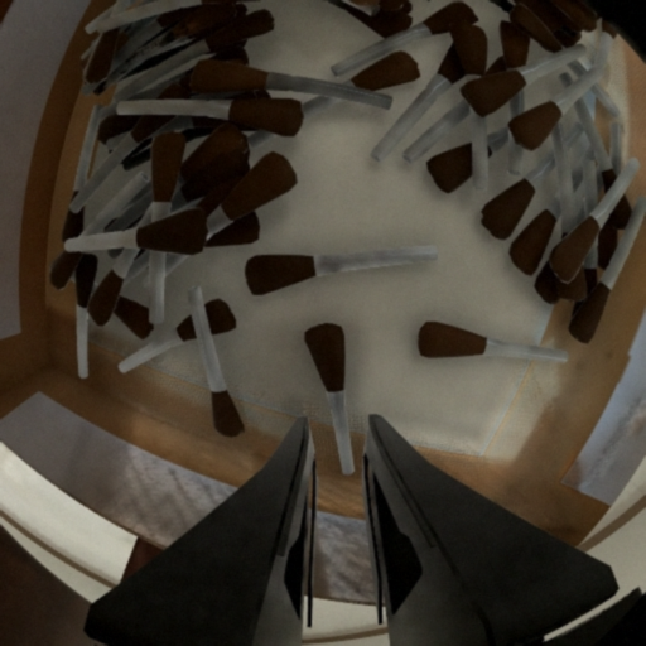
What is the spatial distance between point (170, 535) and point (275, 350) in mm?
70

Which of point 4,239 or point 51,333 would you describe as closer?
point 4,239

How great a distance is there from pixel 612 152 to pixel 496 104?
59 millimetres

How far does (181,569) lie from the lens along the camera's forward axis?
30 mm

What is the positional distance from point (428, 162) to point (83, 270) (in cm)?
12.1

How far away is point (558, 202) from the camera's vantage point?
0.08 m

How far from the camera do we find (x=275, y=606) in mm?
32

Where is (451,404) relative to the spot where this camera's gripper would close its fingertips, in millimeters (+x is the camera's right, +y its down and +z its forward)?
(41, -6, 7)

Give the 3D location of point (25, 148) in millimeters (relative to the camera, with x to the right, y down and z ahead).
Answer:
(-116, -68, 71)

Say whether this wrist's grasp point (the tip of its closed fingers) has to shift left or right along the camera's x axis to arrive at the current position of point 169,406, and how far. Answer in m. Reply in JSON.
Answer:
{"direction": "left", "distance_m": 0.066}

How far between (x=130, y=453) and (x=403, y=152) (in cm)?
13.8

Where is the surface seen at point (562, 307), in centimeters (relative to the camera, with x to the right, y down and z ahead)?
(8.4, -0.6, 9.0)

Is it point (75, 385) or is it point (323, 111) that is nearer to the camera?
point (323, 111)

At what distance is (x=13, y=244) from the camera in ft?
0.27

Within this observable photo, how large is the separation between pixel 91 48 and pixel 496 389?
195mm

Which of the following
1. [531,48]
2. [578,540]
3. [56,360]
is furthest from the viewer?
[56,360]

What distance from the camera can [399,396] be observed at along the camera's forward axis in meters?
0.10

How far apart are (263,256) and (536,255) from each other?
0.09 m

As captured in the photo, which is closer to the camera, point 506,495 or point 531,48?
point 531,48

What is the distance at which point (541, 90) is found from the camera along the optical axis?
2.76 inches

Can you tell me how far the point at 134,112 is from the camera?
0.222 ft

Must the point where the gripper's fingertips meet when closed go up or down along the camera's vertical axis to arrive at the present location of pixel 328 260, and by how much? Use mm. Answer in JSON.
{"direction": "up", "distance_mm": 53}

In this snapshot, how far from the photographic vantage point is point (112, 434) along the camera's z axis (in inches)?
3.95

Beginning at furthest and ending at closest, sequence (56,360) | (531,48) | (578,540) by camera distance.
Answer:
(56,360), (578,540), (531,48)

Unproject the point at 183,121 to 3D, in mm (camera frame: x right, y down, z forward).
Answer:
(-43, -62, 78)

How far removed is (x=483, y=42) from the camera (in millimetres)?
61

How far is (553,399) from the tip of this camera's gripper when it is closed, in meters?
0.09
